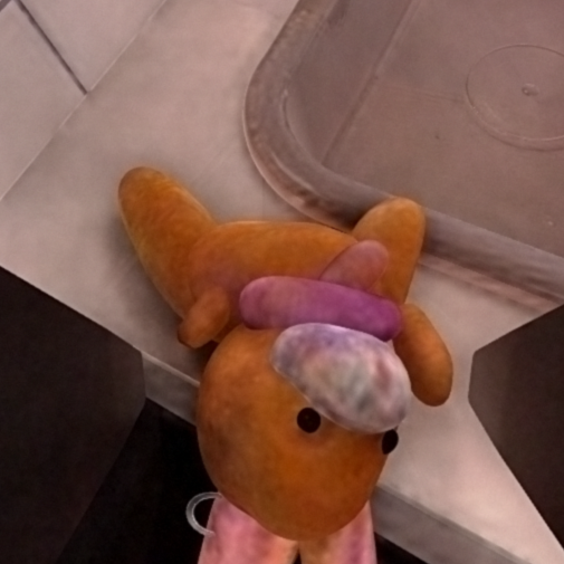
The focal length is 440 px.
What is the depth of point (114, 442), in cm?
7.6
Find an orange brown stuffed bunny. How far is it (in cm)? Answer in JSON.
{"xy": [282, 404], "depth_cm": 7.3}
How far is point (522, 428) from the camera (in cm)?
7.1
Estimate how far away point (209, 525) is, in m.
0.085
